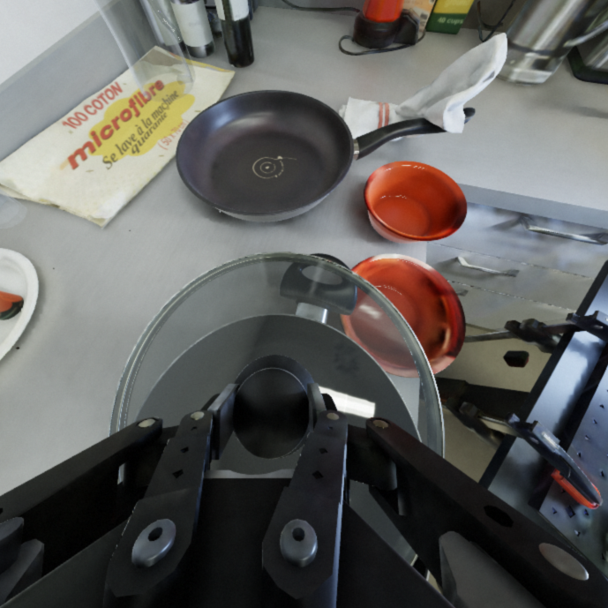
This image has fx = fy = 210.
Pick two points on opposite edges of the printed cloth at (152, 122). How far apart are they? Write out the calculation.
Physical size ≈ 53.5 cm
Edges: (37, 201), (230, 70)
Size in pixels = √((230 − 37)² + (201 − 70)²) = 233 px
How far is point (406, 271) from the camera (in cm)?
29.6
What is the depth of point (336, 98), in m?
0.505
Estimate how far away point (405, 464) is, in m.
0.064
